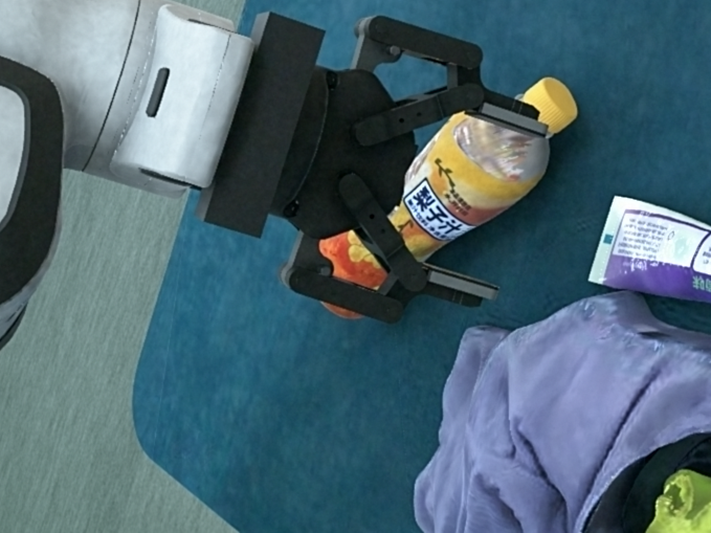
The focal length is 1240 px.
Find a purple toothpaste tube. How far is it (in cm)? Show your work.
Position in the image: (666, 263)
Opposite edges: (683, 299), (705, 224)
Span in pixels = √((705 - 683)² + (299 - 224)²) = 78 px
Physical span ≈ 4.0 cm
Distance = focal length × physical span / span in pixels = 1240 × 4.0 / 78 = 63.6 cm
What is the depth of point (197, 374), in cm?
103.5
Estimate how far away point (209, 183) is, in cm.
50.2
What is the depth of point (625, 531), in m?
0.625
